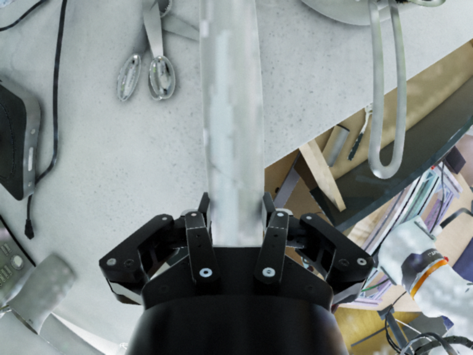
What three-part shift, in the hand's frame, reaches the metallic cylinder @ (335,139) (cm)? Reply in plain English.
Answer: You'd move 18 cm right, 3 cm up and 19 cm forward.
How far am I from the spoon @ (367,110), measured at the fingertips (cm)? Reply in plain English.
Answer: Around 36 cm, I'd say.
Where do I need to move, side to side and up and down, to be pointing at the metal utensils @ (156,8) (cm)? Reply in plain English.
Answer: That's 8 cm left and 19 cm up.
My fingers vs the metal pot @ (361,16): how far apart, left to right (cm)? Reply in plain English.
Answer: 12 cm right to line up with the metal pot @ (361,16).
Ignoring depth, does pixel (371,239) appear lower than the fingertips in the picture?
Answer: Yes.
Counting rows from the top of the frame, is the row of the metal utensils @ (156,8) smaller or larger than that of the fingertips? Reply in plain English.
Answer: The row number is smaller for the metal utensils @ (156,8).
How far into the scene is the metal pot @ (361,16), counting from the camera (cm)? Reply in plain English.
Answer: Depth: 13 cm.
